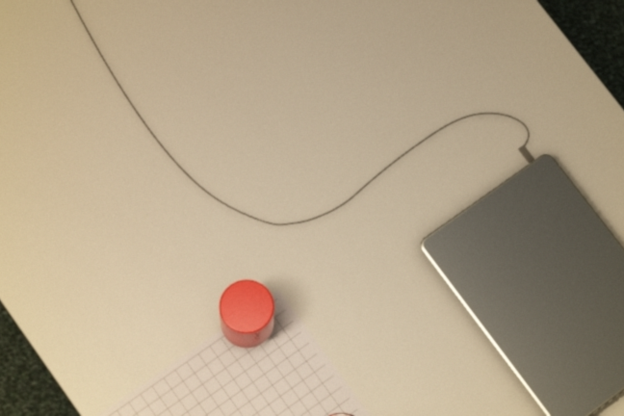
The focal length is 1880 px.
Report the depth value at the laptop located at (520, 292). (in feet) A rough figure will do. 8 feet
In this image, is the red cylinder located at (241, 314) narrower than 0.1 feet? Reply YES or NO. NO
